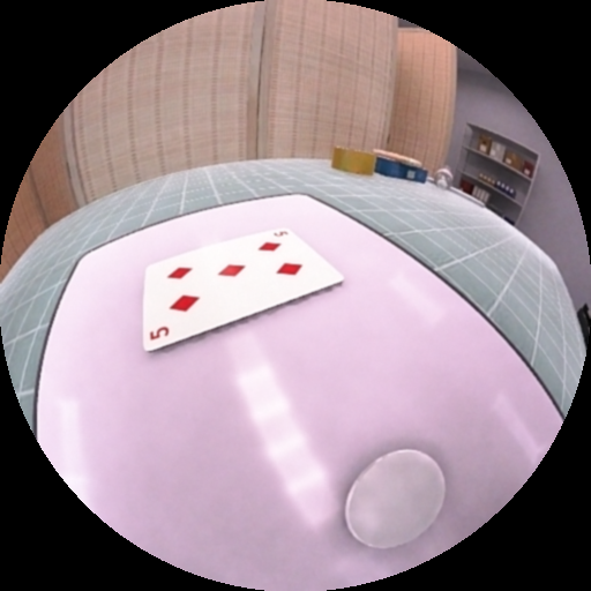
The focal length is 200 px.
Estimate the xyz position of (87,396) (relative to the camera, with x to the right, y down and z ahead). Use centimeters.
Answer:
(-7.5, 3.6, 3.9)

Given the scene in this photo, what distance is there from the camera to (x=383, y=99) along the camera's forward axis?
43.2cm

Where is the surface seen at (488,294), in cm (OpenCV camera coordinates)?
(13.8, 0.0, 10.0)

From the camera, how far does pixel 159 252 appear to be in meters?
0.103

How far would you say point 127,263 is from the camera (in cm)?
9.5

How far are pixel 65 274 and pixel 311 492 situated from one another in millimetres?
215

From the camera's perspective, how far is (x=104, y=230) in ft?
0.472

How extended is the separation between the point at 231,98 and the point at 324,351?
573 millimetres

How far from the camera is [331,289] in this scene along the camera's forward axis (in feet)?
0.286

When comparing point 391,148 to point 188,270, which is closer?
point 188,270

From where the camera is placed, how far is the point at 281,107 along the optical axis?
0.376m

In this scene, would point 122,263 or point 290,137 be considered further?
point 290,137

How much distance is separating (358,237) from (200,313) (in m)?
0.104

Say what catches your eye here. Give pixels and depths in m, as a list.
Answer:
- playing card [269, 279]: 0.086 m
- small round disc [396, 494]: 0.027 m
- yellow tape roll [358, 163]: 0.330 m

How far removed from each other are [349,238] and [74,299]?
177mm

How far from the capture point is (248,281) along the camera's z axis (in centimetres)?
8.4

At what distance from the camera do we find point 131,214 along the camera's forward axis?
170 millimetres

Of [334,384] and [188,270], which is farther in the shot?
[188,270]
